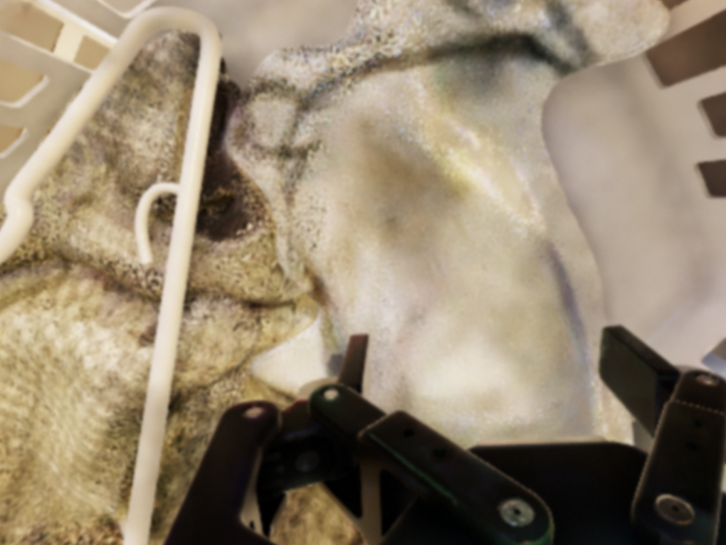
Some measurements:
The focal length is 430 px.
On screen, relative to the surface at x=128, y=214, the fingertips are lower.
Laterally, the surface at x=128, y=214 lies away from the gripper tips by 5.9 in to the left.
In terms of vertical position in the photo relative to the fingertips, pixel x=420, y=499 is further down.
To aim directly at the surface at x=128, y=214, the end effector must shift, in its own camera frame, up.
